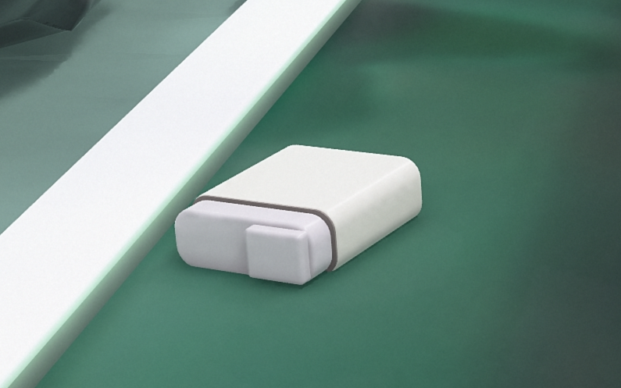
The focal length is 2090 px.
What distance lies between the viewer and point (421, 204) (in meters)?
0.512

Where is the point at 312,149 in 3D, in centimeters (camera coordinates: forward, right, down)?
(52.1, 0.0, -1.1)

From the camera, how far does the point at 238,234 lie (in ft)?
1.578

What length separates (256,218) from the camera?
478mm

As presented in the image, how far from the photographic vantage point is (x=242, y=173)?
0.507 meters

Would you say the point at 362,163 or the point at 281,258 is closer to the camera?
the point at 281,258

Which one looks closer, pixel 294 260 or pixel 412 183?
pixel 294 260

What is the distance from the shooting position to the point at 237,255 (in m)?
0.483

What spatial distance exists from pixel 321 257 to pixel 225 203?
30 millimetres

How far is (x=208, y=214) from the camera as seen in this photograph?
0.484m

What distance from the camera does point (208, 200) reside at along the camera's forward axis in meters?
0.493

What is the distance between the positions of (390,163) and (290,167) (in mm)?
24

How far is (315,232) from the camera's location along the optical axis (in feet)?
1.551

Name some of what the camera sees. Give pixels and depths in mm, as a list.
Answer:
- white component (291, 230): 472 mm

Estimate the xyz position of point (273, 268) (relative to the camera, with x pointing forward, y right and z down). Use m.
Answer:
(0.474, -0.008, 0.017)

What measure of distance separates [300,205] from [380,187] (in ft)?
0.078
